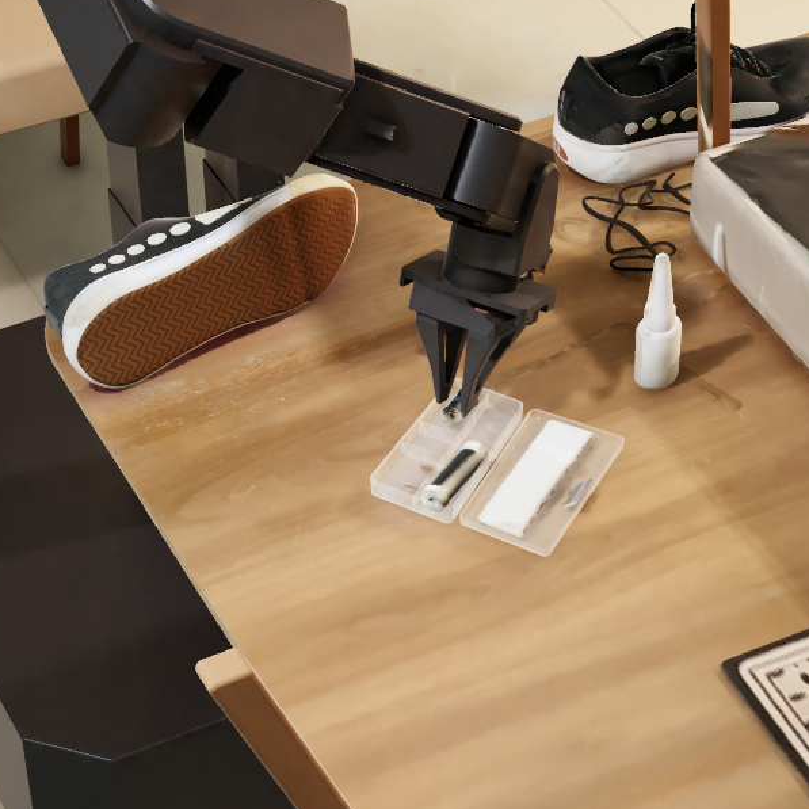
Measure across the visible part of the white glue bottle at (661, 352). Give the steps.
Physical size ~ 3.5 cm
Opposite edges: (635, 351), (680, 353)
Size in pixels = sqrt((680 - 635)**2 + (353 - 351)**2) = 45 px
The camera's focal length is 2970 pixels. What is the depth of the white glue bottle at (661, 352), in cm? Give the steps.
Depth = focal length * physical size / size in pixels = 2970 * 3.5 / 45 = 231.0 cm
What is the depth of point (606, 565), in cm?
211.1
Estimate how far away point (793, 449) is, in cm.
219.5
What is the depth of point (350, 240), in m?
2.34
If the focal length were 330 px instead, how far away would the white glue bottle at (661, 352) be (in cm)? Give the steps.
Depth = focal length * physical size / size in pixels = 330 * 3.5 / 45 = 25.7 cm
